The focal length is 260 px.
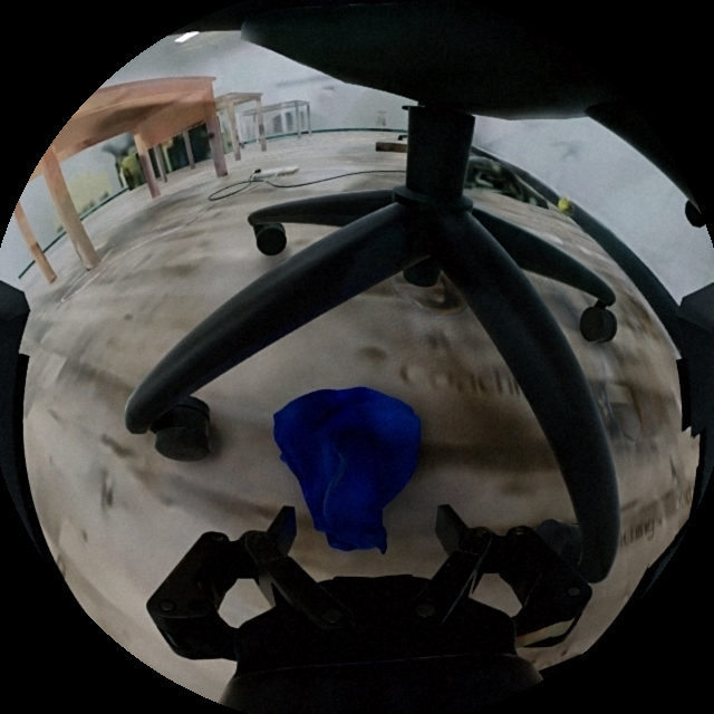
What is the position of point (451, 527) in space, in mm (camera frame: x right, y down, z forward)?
(49, 88, 106)

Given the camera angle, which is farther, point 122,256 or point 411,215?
point 122,256

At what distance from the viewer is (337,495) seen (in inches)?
5.86

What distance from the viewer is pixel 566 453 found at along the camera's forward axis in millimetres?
116

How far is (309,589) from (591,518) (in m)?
0.17

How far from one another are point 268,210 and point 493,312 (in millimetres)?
364

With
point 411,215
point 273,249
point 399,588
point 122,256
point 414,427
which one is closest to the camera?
point 399,588

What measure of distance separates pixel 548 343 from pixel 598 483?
0.10 metres

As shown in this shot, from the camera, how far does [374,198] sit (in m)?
0.23

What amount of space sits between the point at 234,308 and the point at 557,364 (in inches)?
8.51

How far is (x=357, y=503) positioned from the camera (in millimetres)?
133

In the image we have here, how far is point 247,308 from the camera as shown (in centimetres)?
16.3

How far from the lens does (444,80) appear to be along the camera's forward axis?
0.08m

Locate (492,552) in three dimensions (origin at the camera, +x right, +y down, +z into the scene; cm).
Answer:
(6.0, 8.7, 7.9)

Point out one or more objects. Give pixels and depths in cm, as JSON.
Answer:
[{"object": "black office chair", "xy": [404, 233], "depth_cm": 18.6}, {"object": "blue cloth", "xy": [356, 426], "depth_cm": 20.2}]

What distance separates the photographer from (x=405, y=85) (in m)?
0.10

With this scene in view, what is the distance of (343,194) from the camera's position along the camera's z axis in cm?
25.8

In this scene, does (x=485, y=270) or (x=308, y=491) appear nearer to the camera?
(x=485, y=270)
